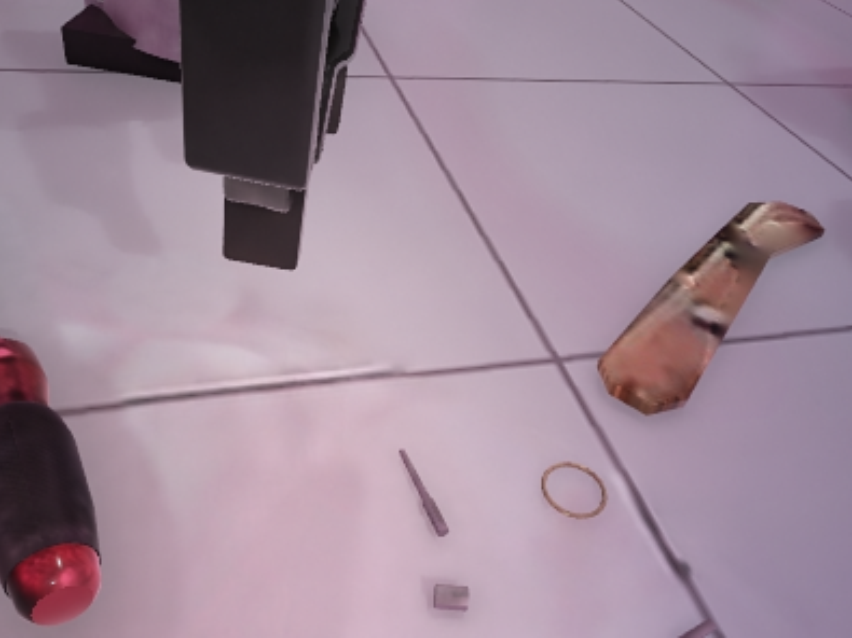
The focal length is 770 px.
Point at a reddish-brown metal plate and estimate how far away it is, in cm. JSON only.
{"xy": [648, 371], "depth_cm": 34.3}
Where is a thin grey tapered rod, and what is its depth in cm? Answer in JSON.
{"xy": [430, 507], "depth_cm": 27.5}
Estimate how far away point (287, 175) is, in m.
0.167
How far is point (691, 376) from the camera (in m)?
0.345
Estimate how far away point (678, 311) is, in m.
0.381
